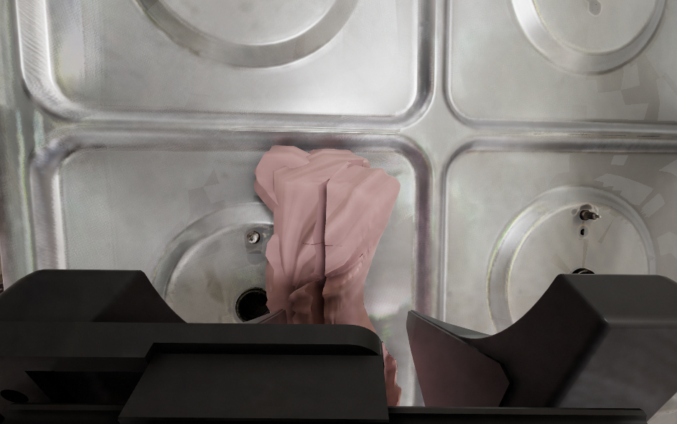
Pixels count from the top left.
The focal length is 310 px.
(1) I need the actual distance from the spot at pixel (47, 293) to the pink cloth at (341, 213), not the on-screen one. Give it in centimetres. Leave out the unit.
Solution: 11.1
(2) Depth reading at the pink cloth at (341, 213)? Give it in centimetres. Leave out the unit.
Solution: 14.9
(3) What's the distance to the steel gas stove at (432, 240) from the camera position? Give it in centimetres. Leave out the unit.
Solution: 21.2
